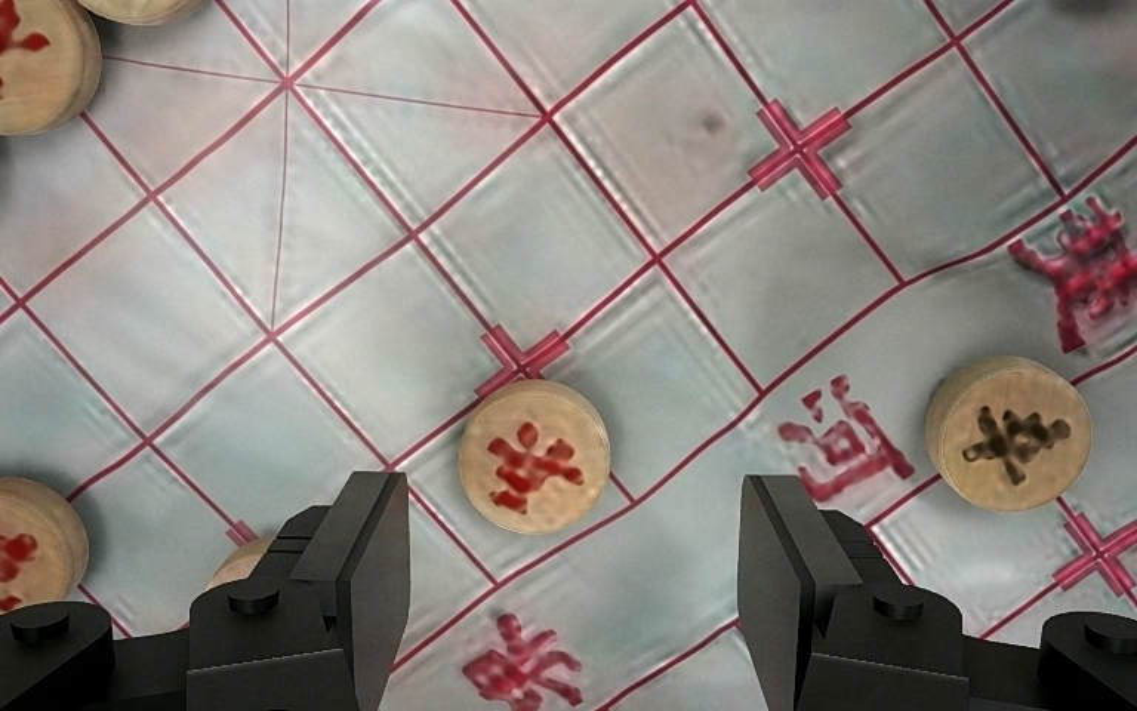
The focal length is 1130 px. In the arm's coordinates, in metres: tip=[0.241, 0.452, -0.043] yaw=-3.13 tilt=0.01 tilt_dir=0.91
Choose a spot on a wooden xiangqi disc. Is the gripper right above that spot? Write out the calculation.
Wooden xiangqi disc: at (1008, 465)
Spot straight below the gripper: (574, 469)
Gap right in the picture ≈ 0.070 m
Gap up in the picture ≈ 0.001 m
Picture right, in the arm's axes = (cos(yaw), sin(yaw)) = (cos(-3.13), sin(-3.13)) = (-1.000, -0.012)
Picture up, in the arm's axes = (-sin(yaw), cos(yaw)) = (0.012, -1.000)
Move = gap right * picture right + gap up * picture up = 0.070 * (-1.000, -0.012) + 0.001 * (0.012, -1.000) = (-0.070, -0.002) m
Target = tip + move = (0.241, 0.452) + (-0.070, -0.002) = (0.171, 0.450) m
Length of the move = sqrt((-0.070)^2 + (-0.002)^2) = 0.070 m
Lined up (within 0.02 m)? 0.070 >= 0.02, so no
